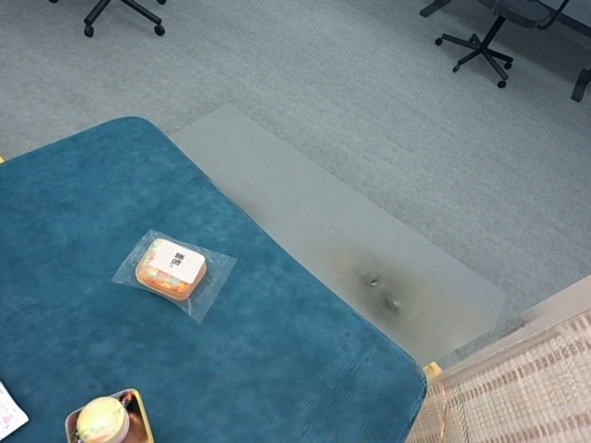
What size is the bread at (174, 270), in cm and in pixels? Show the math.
Physical size: about 13.5 cm
Opposite edges: (131, 250), (219, 291)
Apparent size = sqrt((219 - 131)^2 + (291 - 250)^2) = 97 px
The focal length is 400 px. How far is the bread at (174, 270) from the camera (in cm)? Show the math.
Distance = focal length * physical size / apparent size = 400 * 13.5 / 97 = 55.7 cm
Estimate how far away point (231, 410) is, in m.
0.490
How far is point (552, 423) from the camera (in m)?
0.452
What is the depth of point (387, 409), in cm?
53.8
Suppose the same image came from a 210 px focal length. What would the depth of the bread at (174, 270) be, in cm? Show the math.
Distance = focal length * physical size / apparent size = 210 * 13.5 / 97 = 29.2 cm
